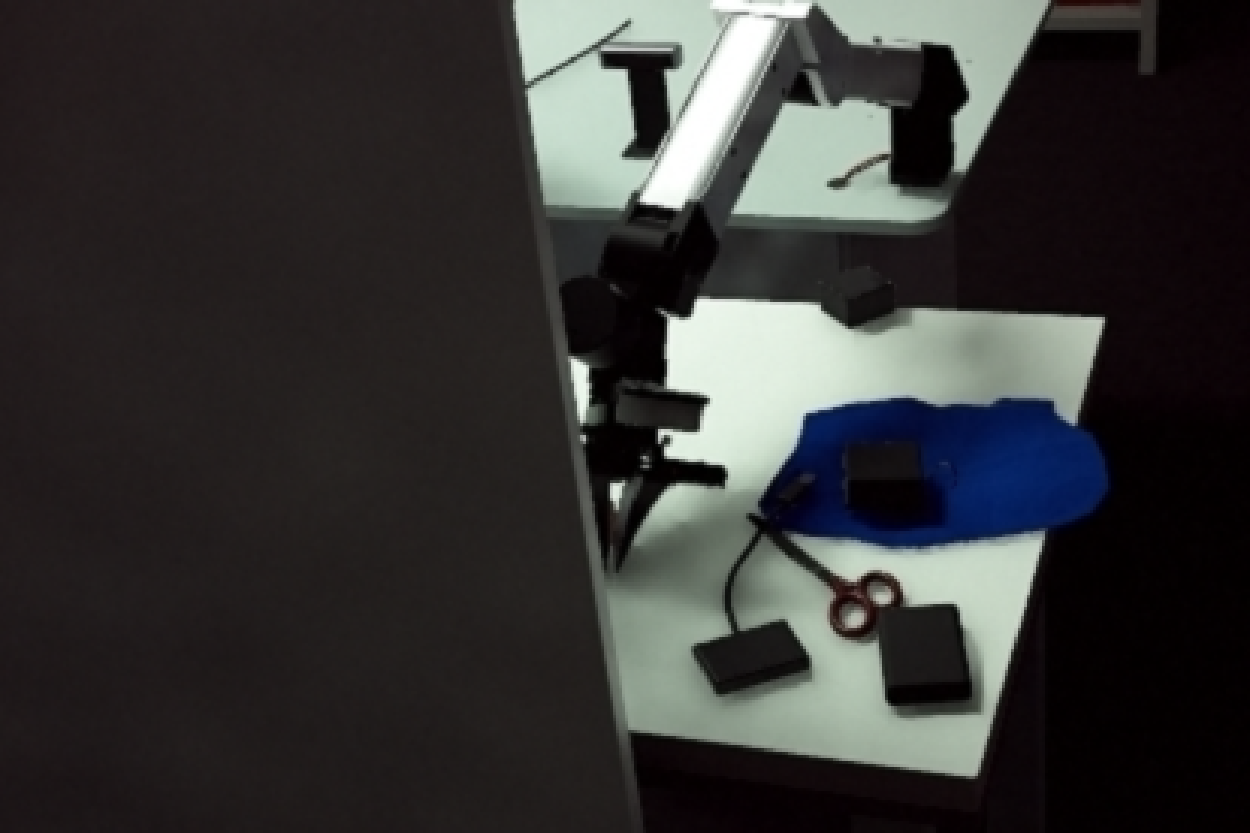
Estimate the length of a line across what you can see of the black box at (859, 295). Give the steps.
Actual span ≈ 6.6 cm
Endpoints: (822, 310), (890, 283)
Apparent span = sqrt((890 - 822)^2 + (310 - 283)^2) = 73 px
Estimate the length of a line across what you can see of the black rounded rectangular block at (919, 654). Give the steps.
Actual span ≈ 5.7 cm
Endpoints: (882, 658), (965, 651)
Apparent span = sqrt((965 - 882)^2 + (658 - 651)^2) = 83 px
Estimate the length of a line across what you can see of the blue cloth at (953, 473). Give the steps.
Actual span ≈ 25.2 cm
Endpoints: (779, 473), (1107, 473)
Apparent span = 1107 - 779 = 328 px
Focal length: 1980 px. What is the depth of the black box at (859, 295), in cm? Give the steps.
Depth = focal length * actual span / apparent span = 1980 * 6.6 / 73 = 179.0 cm
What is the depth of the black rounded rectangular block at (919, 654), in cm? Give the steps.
Depth = focal length * actual span / apparent span = 1980 * 5.7 / 83 = 136.0 cm
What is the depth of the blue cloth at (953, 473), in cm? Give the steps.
Depth = focal length * actual span / apparent span = 1980 * 25.2 / 328 = 152.1 cm
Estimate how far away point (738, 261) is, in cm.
219.3
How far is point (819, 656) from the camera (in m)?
1.411
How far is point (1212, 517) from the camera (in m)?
2.703
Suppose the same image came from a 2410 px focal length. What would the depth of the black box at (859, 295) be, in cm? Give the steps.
Depth = focal length * actual span / apparent span = 2410 * 6.6 / 73 = 217.9 cm
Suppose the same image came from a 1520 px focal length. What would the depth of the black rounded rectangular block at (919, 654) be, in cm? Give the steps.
Depth = focal length * actual span / apparent span = 1520 * 5.7 / 83 = 104.4 cm
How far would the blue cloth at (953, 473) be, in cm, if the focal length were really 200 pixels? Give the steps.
Depth = focal length * actual span / apparent span = 200 * 25.2 / 328 = 15.4 cm
